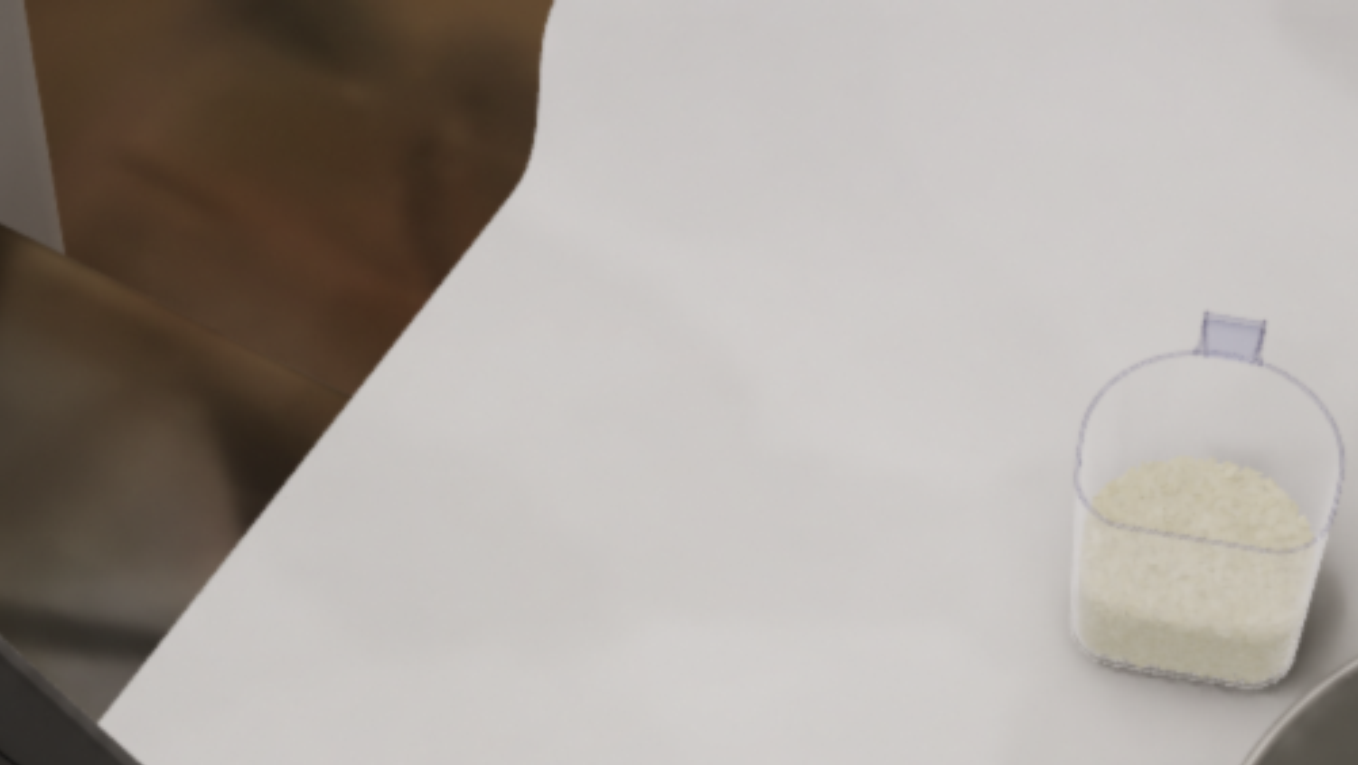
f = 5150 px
(1) How far does the clear container near (1172, 598) lie from the point of view of this shot (feet)?
Solution: 4.5
(2) What width must the gripper clear to close on the clear container near (1172, 598) (feet)?
Solution: 0.2
(3) Please estimate the real-world length of the clear container near (1172, 598), taking its longest visible dimension. (Unit: feet)
Solution: 0.3
